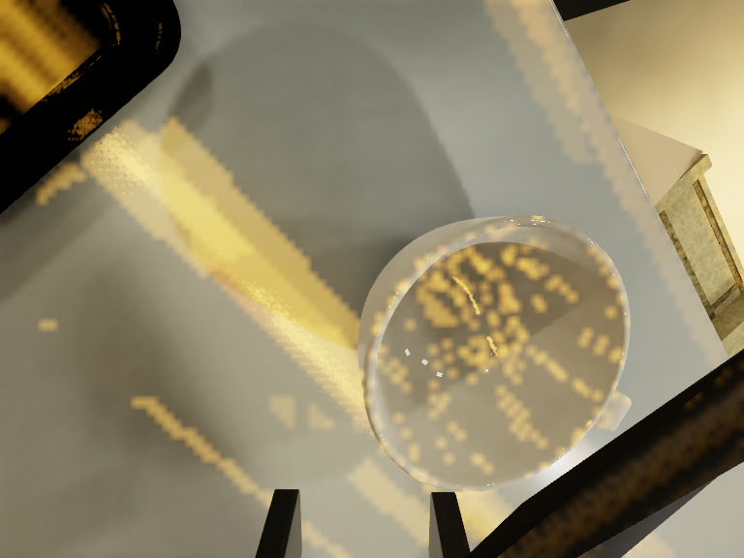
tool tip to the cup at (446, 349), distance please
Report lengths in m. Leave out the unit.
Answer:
0.11
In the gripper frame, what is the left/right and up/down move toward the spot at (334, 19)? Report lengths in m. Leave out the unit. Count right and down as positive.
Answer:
(-0.01, -0.15)
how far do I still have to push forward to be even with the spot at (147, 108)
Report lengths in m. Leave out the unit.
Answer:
0.07
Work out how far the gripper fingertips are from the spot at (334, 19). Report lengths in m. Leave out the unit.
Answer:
0.17
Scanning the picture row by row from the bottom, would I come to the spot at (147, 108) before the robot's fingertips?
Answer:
no
